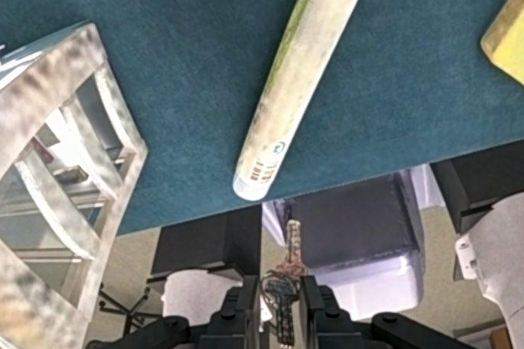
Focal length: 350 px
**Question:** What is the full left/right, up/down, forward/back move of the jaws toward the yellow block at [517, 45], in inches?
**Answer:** 7.4 in right, 6.1 in up and 3.2 in forward

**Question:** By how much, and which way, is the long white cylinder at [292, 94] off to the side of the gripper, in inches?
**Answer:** 0.4 in right

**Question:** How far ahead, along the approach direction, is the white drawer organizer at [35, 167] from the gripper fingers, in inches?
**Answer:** about 1.3 in

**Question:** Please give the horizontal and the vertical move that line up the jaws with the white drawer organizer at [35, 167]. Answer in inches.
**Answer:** 5.8 in left and 2.4 in up

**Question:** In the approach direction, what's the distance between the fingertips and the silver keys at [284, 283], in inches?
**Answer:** about 0.3 in

